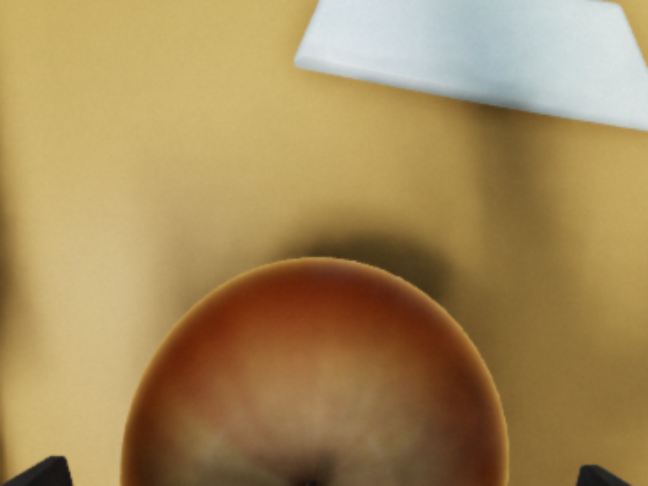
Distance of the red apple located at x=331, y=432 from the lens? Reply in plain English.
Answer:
87 mm, roughly.
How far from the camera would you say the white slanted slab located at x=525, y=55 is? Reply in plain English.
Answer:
Somewhere near 146 mm.
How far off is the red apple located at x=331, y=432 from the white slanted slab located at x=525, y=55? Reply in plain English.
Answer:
Estimated: 112 mm.
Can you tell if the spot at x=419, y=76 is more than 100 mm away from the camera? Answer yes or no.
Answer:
Yes.
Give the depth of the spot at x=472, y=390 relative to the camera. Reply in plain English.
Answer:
Roughly 97 mm from the viewpoint.
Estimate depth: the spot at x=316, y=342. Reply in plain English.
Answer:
I'd estimate 89 mm.
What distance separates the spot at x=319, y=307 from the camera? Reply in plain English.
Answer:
It's about 94 mm away.
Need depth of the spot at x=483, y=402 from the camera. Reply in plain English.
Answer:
I'd say 98 mm.
